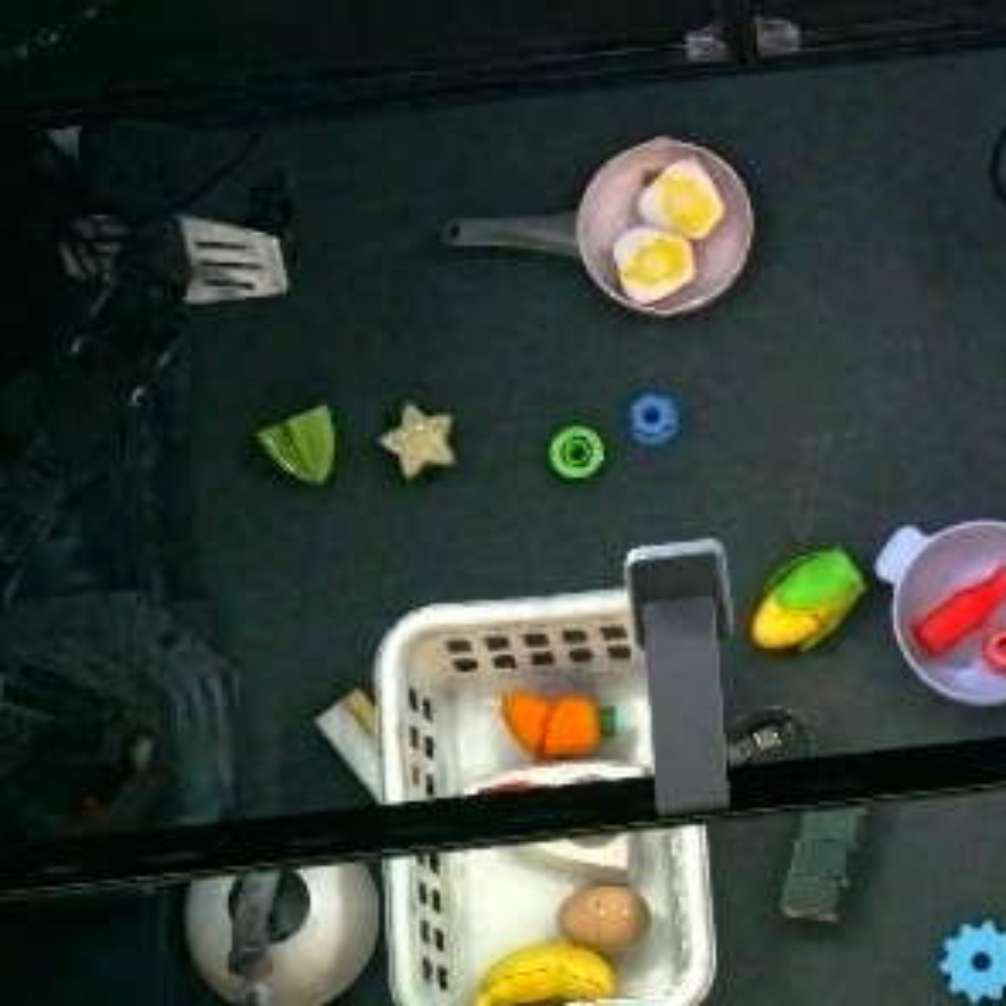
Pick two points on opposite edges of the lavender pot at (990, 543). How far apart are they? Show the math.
True size ≈ 12.6 cm
Edge pixels: (971, 522), (999, 705)
Apparent size = √((999 − 971)² + (705 − 522)²) = 185 px
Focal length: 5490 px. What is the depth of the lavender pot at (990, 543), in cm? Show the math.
Depth = focal length × true size ÷ apparent size = 5490 × 12.6 ÷ 185 = 373.9 cm
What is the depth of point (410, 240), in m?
3.668
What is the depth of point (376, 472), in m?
3.627
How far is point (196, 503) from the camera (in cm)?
362.1
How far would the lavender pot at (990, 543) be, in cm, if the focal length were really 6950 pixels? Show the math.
Depth = focal length × true size ÷ apparent size = 6950 × 12.6 ÷ 185 = 473.4 cm
